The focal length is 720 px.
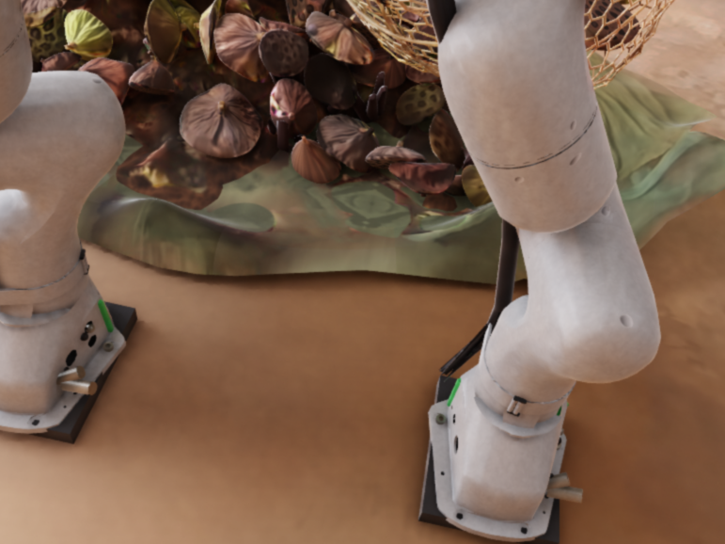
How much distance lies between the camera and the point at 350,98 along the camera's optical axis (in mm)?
1274

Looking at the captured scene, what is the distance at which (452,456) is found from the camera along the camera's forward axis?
0.91 metres

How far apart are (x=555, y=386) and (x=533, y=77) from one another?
39.4 cm

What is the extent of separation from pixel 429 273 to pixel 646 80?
67.5cm

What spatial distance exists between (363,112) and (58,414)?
2.402ft

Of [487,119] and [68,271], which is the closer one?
[487,119]

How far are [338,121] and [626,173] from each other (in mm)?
531

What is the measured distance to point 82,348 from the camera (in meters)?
0.92

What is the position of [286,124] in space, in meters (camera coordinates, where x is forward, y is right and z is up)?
(1.238, -0.130, 0.253)

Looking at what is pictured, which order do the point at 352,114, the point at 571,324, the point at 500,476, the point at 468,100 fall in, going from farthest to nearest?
the point at 352,114, the point at 500,476, the point at 571,324, the point at 468,100

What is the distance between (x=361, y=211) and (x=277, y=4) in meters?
0.49

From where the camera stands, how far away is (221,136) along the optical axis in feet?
4.07

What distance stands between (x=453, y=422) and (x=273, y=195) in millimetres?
506

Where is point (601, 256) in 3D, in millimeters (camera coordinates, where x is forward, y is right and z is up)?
(646, 217, 14)

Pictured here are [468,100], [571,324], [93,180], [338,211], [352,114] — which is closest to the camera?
[468,100]

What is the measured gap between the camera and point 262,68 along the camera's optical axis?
1267 mm

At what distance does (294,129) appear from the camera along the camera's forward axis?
1267 mm

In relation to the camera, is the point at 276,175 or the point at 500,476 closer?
the point at 500,476

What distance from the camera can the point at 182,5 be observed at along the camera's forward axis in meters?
1.34

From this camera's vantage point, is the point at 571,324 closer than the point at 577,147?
No

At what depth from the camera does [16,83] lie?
607 millimetres

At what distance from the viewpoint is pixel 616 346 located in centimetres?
61.1

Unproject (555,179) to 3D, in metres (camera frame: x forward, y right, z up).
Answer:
(0.562, 0.152, 0.073)
